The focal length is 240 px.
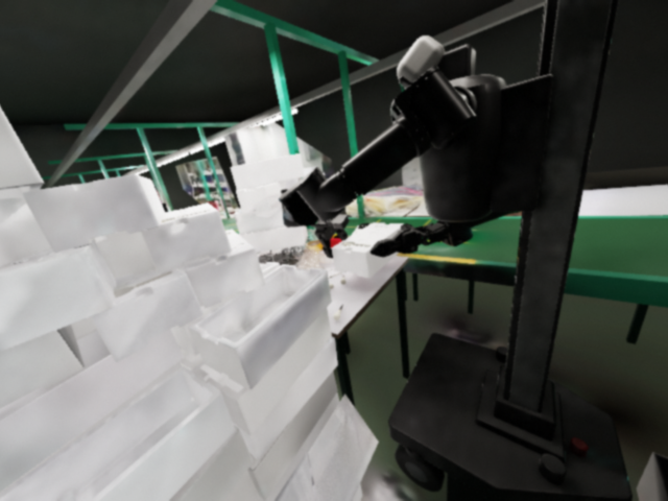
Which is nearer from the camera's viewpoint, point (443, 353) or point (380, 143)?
point (380, 143)

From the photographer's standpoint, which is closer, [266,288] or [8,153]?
[8,153]

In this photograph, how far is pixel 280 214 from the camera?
3.862 ft

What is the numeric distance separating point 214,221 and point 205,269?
4.54 inches

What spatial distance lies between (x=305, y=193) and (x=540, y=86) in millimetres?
525

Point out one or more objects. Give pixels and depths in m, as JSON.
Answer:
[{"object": "large white foam box", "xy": [285, 169], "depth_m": 1.105}, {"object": "white foam container", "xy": [252, 319], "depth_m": 0.638}]

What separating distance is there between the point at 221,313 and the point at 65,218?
1.119 feet

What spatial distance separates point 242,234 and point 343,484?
1.000 metres

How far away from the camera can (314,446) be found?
64.8 cm

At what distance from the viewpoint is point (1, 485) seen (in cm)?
32.2

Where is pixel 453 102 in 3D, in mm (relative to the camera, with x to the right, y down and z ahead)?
(217, -279, 482)

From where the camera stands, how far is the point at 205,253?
551mm

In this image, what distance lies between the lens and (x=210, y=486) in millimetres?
440

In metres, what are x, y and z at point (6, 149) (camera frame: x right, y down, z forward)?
(-0.424, -0.130, 0.267)

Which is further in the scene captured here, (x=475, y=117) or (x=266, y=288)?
(x=266, y=288)

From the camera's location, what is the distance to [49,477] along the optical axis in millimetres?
362

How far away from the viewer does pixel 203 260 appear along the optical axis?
0.554 m

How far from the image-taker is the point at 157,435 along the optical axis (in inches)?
18.83
